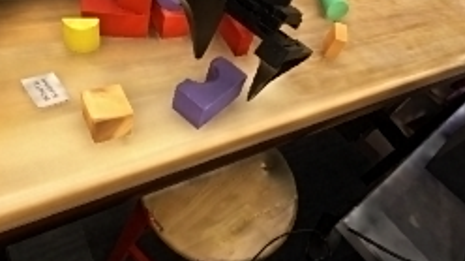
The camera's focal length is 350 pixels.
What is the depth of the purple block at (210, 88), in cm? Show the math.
Real size ~ 8.2 cm
Endpoints: (179, 114), (236, 67)
Size in pixels = sqrt((236 - 179)**2 + (114 - 67)**2) = 74 px
Distance = focal length * real size / size in pixels = 350 * 8.2 / 74 = 38.8 cm
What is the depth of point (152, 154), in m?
0.348
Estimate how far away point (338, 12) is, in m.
0.553
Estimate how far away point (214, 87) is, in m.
0.369
